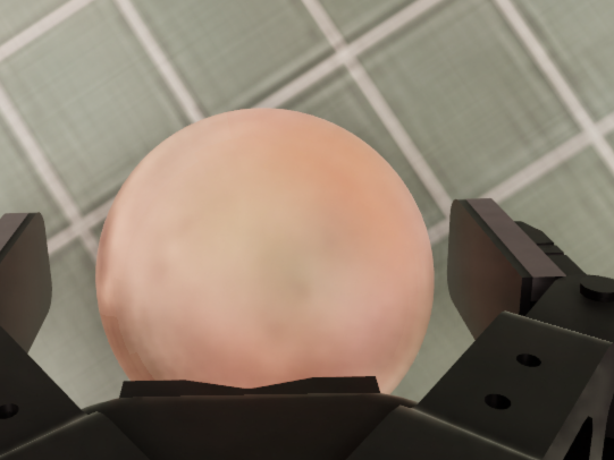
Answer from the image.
excess range of the surface at (366, 73) relative to the surface at (319, 139) - 5.0 cm
the surface at (427, 216) range from camera - 17.8 cm
the surface at (74, 453) depth - 6.3 cm
